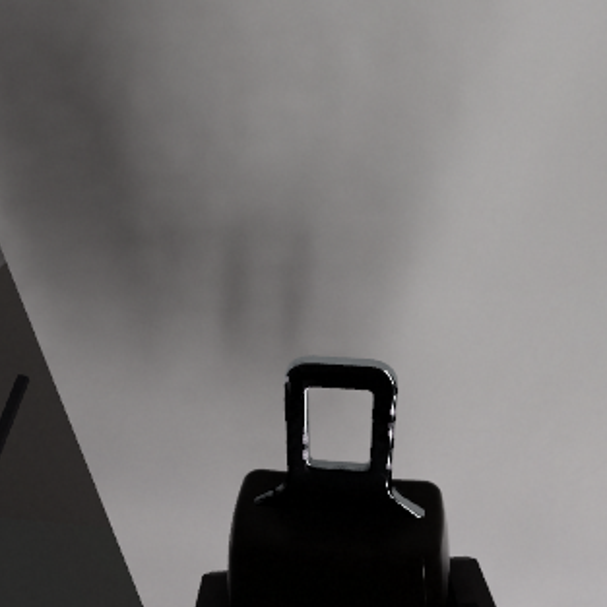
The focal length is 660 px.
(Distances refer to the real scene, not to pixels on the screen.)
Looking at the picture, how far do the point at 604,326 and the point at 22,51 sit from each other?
16.4 centimetres

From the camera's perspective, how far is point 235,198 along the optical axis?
0.159m

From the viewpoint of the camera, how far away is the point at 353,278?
0.180m

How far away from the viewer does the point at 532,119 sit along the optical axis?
0.436 feet

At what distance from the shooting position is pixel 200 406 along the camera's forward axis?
0.248 metres

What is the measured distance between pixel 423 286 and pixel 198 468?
0.520 feet

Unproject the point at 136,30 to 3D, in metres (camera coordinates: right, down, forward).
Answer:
(-0.032, -0.052, 0.124)

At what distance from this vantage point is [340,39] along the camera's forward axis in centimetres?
12.2

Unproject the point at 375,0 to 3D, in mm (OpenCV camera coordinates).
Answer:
(13, -54, 115)

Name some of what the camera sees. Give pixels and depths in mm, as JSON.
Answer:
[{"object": "black buckle", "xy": [336, 528], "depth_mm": 146}]

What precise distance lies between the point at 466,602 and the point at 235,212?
0.345ft

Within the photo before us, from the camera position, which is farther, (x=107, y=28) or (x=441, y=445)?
(x=441, y=445)

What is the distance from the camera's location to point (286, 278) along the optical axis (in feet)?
0.599

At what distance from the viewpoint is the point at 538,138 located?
137 mm

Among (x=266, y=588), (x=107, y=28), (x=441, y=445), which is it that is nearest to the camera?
(x=107, y=28)

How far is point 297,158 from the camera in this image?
147mm

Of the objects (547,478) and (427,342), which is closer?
(427,342)

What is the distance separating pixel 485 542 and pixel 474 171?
0.857 feet
